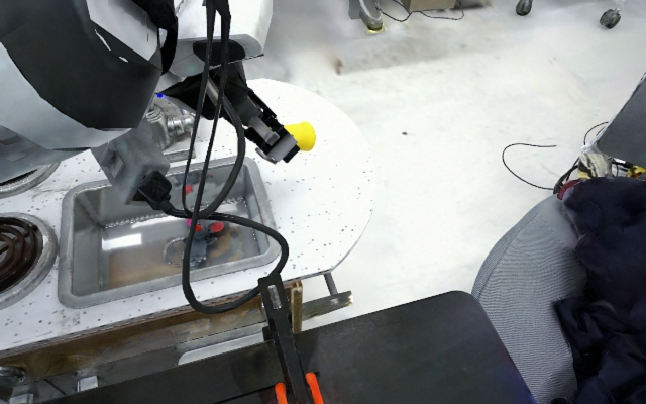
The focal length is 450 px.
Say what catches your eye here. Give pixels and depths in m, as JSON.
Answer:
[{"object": "navy cloth", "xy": [598, 217], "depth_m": 0.675}]

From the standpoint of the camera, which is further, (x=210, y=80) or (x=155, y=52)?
(x=210, y=80)

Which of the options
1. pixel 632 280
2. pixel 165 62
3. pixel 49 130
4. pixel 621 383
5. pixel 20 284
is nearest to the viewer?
pixel 49 130

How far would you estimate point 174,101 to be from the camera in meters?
0.358

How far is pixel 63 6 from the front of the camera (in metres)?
0.171

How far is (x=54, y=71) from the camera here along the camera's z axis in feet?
0.570

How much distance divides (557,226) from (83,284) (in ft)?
2.254

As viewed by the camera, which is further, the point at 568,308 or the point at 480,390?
the point at 568,308

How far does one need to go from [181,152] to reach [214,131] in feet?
1.362

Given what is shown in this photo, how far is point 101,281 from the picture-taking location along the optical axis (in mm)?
588

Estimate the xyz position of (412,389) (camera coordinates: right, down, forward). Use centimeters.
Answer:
(6.3, 13.2, 31.9)

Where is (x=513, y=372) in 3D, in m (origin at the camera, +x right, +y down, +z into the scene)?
(0.138, 0.124, 0.330)

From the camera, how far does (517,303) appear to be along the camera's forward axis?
24.95 inches

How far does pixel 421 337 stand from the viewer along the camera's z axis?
0.343 meters

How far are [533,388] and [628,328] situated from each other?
15.7 centimetres

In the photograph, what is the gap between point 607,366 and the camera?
1.815 ft

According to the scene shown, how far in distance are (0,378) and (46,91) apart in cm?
44.8

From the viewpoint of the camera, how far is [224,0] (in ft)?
0.659
